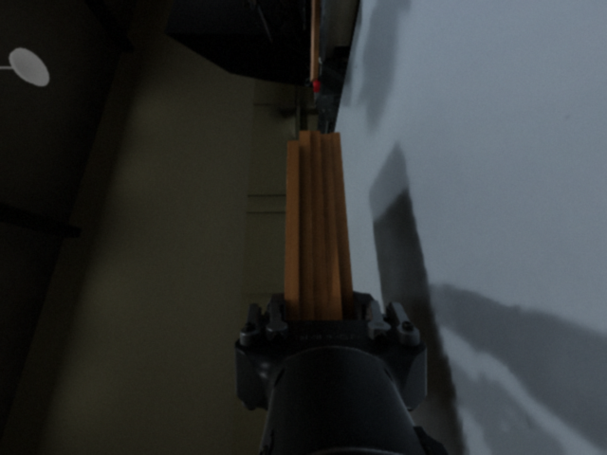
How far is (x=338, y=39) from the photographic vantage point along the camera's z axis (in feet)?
1.721

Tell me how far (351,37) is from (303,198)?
52.3 cm

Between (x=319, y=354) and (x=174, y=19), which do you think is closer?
(x=319, y=354)

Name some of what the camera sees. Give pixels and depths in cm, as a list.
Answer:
- tan board (304, 187): 22.0 cm

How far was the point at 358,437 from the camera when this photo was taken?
49 millimetres

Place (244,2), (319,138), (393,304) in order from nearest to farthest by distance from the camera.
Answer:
(393,304) < (319,138) < (244,2)

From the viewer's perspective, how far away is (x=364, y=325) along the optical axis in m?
0.128

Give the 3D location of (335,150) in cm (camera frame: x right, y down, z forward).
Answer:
(3.5, -8.5, 25.0)

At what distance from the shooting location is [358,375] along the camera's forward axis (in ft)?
0.229

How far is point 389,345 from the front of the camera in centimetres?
10.7

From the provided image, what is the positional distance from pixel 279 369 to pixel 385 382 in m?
0.040

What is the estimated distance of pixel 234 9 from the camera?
1.043m

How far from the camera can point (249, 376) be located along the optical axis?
10.0 centimetres

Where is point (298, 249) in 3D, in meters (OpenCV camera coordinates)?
(-0.004, 0.019, 0.191)

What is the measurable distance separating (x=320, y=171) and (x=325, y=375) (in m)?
0.191

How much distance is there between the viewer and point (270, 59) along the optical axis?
1089mm

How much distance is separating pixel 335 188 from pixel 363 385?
18.8 centimetres

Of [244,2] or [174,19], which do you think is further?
[174,19]
